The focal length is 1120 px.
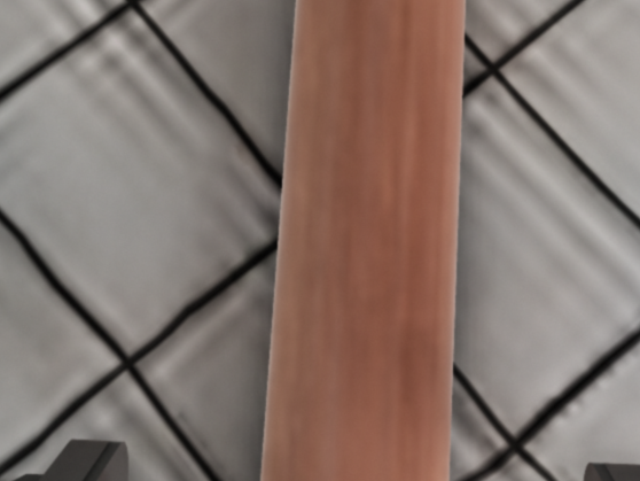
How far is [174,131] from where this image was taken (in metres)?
0.182

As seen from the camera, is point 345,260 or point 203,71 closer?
point 345,260

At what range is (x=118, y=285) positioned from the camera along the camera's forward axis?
0.582 ft

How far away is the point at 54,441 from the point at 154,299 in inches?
1.02

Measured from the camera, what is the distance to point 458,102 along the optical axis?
162 mm

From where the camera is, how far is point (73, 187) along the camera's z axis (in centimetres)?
18.0

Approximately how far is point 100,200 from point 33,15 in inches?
1.34

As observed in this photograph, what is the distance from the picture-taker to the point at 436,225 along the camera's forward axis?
6.08 inches

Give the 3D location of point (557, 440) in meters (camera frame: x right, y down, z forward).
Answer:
(0.036, 0.030, 0.171)

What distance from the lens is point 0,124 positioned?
0.183 metres

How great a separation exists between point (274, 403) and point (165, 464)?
0.028 m

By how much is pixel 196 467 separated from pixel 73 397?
0.022 m

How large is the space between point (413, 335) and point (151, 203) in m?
0.053

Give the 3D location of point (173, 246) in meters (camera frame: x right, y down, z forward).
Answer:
(-0.023, 0.001, 0.178)

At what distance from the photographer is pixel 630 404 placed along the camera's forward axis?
0.172 m

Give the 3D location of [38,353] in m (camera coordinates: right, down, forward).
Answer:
(-0.043, 0.017, 0.176)

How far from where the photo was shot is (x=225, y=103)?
18.3 centimetres

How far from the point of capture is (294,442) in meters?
0.148

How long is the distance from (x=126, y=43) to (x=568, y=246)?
0.079 metres

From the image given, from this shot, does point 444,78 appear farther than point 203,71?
No
